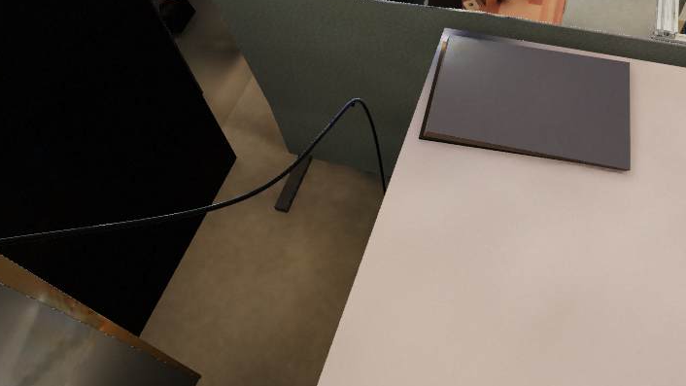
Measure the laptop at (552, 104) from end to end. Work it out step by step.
Real span ≈ 31.0 cm
Opposite edges: (431, 86), (630, 117)
Span in pixels = sqrt((630 - 431)^2 + (117 - 86)^2) = 201 px
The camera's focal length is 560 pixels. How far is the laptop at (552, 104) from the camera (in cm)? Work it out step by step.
Distance from the camera = focal length * real span / span in pixels = 560 * 31.0 / 201 = 86.4 cm
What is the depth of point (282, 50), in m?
1.259
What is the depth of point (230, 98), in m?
1.851
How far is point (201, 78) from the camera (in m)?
1.910
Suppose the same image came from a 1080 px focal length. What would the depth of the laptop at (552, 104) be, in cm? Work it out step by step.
Distance from the camera = focal length * real span / span in pixels = 1080 * 31.0 / 201 = 166.6 cm
